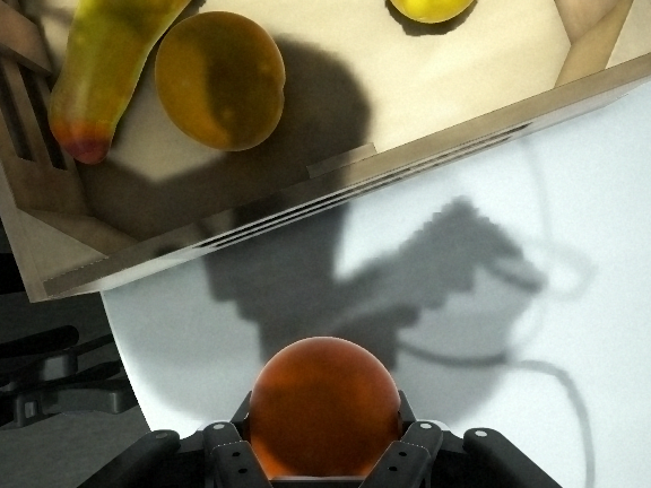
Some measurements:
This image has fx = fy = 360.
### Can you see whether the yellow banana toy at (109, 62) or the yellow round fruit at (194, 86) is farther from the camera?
The yellow banana toy.

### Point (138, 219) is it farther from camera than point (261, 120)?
Yep.

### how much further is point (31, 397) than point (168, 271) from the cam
43 mm.

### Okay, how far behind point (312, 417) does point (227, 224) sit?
21 mm.

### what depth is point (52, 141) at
202 mm.

